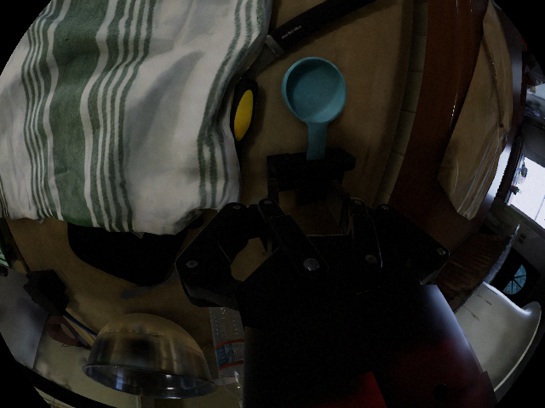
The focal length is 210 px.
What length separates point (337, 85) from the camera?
0.639ft

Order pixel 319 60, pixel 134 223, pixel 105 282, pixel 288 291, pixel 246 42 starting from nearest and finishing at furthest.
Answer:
pixel 288 291 → pixel 246 42 → pixel 319 60 → pixel 134 223 → pixel 105 282

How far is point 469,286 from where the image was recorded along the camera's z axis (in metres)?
0.135

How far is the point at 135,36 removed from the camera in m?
0.119

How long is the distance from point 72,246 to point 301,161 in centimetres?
33.2

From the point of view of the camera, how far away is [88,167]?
0.153 m

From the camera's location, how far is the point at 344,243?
9.5 centimetres

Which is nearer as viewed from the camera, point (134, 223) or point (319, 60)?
point (319, 60)

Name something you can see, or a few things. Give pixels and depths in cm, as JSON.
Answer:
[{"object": "teal measuring cup", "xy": [312, 93], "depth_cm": 21.0}, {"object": "steel bowl", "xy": [129, 359], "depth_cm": 18.0}, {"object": "brown crumpled paper", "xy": [470, 150], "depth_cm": 10.7}]

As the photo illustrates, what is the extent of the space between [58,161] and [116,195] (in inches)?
3.79

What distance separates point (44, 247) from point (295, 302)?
0.396m

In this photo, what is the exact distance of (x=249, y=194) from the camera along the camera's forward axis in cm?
25.4

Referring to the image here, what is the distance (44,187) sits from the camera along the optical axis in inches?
5.55

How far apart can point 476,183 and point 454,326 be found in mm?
200

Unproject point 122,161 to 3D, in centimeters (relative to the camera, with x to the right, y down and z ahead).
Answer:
(-14.5, -4.1, 16.1)

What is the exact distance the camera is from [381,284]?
71 mm

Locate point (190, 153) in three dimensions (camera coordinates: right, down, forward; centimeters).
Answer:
(-7.5, -4.6, 17.6)

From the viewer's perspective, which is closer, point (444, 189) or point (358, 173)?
point (444, 189)
